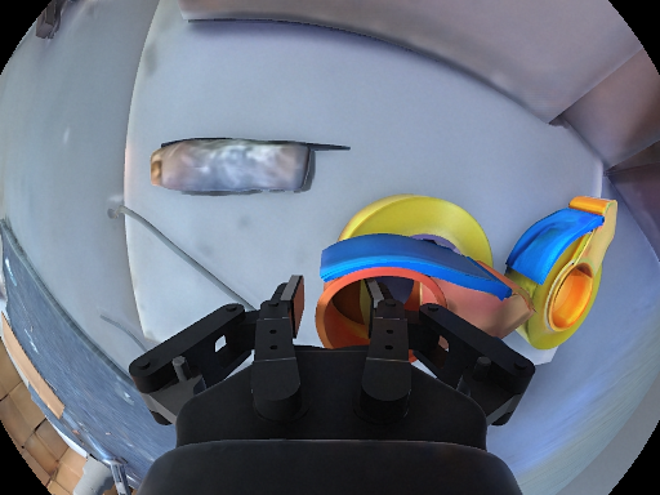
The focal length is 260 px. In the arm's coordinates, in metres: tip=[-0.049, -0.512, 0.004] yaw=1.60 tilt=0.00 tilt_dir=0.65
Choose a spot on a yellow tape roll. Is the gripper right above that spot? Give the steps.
Yellow tape roll: at (428, 219)
Spot straight below the gripper: (332, 255)
Offset right in the image ≈ 0.069 m
Offset up in the image ≈ 0.039 m
Image right, in the arm's axes = (cos(yaw), sin(yaw)) = (cos(1.60), sin(1.60)) = (-0.029, 1.000)
Image up, in the arm's axes = (-sin(yaw), cos(yaw)) = (-1.000, -0.029)
Move = offset right × image right + offset up × image up = 0.069 × (-0.029, 1.000) + 0.039 × (-1.000, -0.029) = (-0.041, 0.068) m
Target = tip + move = (-0.049, -0.512) + (-0.041, 0.068) = (-0.090, -0.444) m
Length of the move = √((-0.041)² + 0.068²) = 0.079 m
Lined up (within 0.02 m)? 0.079 ≥ 0.02, so no
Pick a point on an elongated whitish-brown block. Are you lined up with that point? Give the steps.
Elongated whitish-brown block: at (246, 169)
Spot straight below the gripper: (332, 255)
Offset right in the image ≈ -0.069 m
Offset up in the image ≈ 0.077 m
Image right, in the arm's axes = (cos(yaw), sin(yaw)) = (cos(1.60), sin(1.60)) = (-0.029, 1.000)
Image up, in the arm's axes = (-sin(yaw), cos(yaw)) = (-1.000, -0.029)
Move = offset right × image right + offset up × image up = -0.069 × (-0.029, 1.000) + 0.077 × (-1.000, -0.029) = (-0.075, -0.071) m
Target = tip + move = (-0.049, -0.512) + (-0.075, -0.071) = (-0.124, -0.583) m
Length of the move = √((-0.075)² + (-0.071)²) = 0.103 m
Lined up (within 0.02 m)? 0.103 ≥ 0.02, so no
